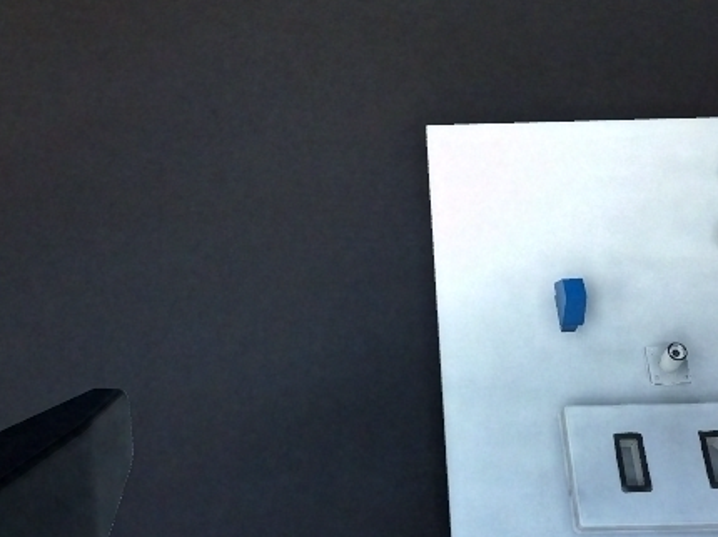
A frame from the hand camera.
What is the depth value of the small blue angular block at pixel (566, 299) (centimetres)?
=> 37.3 cm
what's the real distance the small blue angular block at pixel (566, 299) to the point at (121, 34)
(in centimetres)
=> 30.8 cm
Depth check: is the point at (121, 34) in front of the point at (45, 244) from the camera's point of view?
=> no
